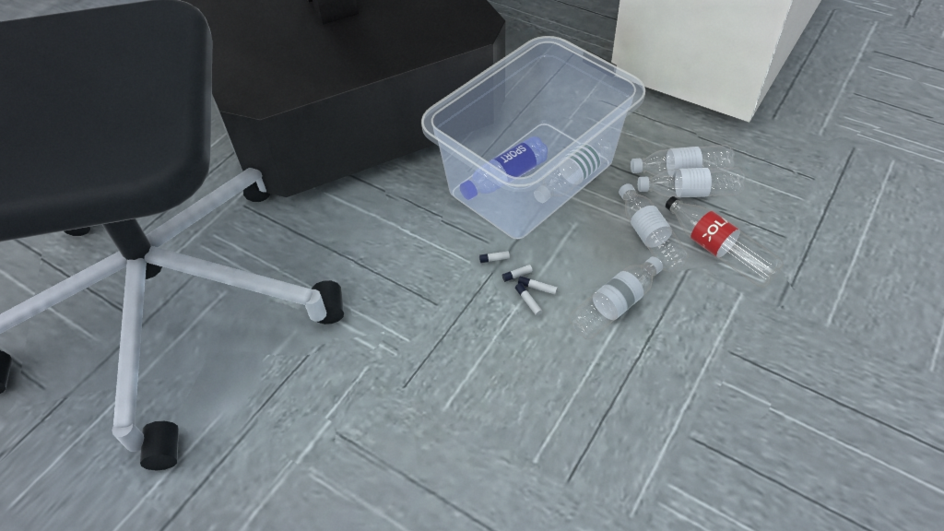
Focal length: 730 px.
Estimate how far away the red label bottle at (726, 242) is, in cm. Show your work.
True size: about 23.9 cm
Edge pixels: (672, 204), (776, 277)
Size in pixels = sqrt((776 - 672)^2 + (277 - 204)^2) = 127 px
Depth = focal length * true size / size in pixels = 730 * 23.9 / 127 = 137.4 cm
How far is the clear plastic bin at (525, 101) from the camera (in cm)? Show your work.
True size: about 41.7 cm
Edge pixels: (450, 194), (609, 61)
Size in pixels = sqrt((609 - 450)^2 + (194 - 61)^2) = 207 px
Depth = focal length * true size / size in pixels = 730 * 41.7 / 207 = 147.1 cm
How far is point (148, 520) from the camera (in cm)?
114.2
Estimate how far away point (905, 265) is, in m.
1.396
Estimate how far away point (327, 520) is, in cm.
113.3
